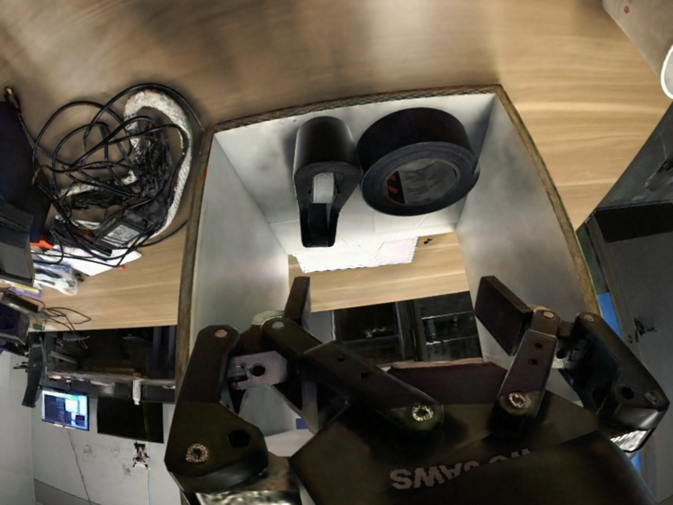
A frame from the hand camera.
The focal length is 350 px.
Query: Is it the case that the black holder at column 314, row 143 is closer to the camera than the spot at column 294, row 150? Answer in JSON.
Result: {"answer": true}
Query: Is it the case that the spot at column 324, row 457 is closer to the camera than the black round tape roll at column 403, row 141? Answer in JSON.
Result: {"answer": true}
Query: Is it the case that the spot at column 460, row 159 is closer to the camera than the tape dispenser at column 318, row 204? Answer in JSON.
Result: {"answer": true}
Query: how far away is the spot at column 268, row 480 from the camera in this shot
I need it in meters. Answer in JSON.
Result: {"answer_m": 0.066}
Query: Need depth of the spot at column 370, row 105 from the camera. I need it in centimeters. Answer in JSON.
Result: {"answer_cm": 30.7}
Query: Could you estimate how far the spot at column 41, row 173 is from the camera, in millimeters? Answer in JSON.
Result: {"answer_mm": 326}
